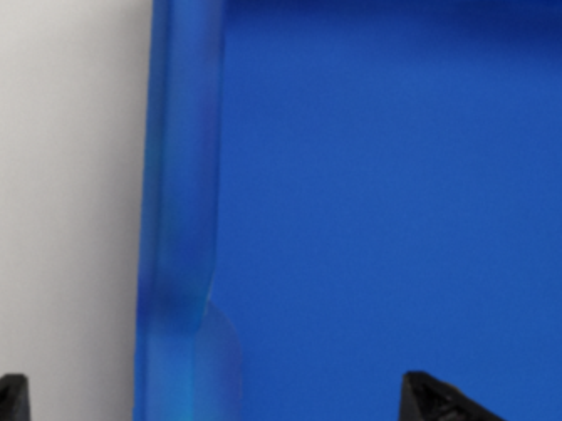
Is the surface at (x=327, y=378) less than 20 inches away from where the picture was taken? Return a boolean.
=> True
From the camera, how far is the surface at (x=131, y=361), in inches?
=> 10.8 inches
what is distance of the surface at (x=537, y=81) to the camera
Report lengths in inches.
=> 12.7 inches
